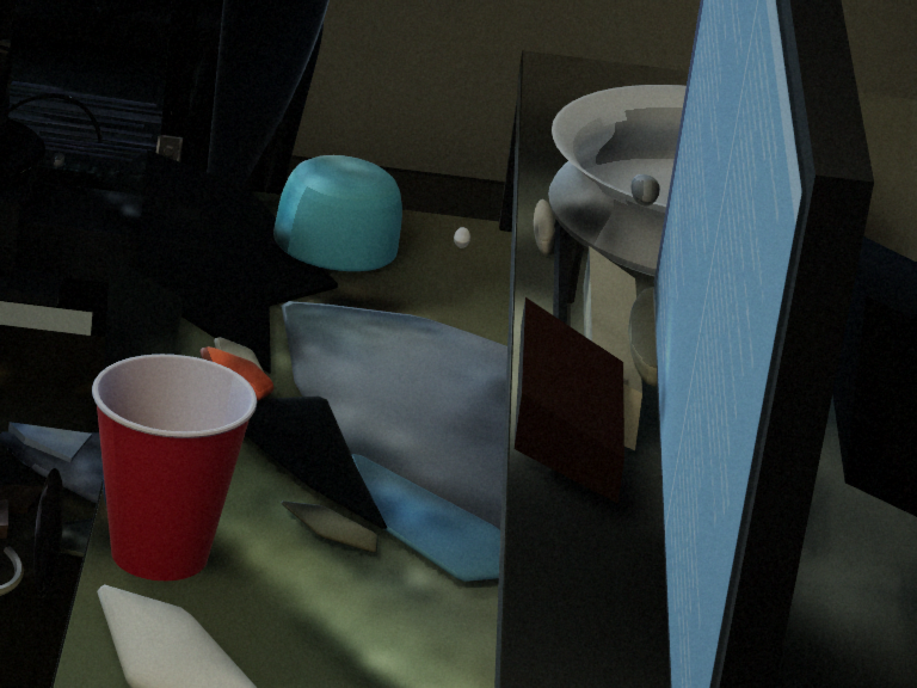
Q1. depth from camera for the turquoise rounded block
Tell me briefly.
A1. It's 251 cm away.

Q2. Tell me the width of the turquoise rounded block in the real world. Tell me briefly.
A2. Roughly 9 cm.

